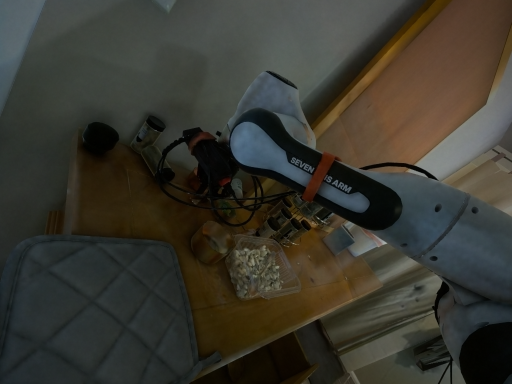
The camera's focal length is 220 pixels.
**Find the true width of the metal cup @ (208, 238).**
Approximately 9.1 centimetres.

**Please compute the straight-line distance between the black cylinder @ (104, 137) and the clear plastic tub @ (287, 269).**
Approximately 50.0 centimetres.

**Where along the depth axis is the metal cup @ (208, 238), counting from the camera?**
Approximately 50.7 centimetres.

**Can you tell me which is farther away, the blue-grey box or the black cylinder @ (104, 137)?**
The blue-grey box.

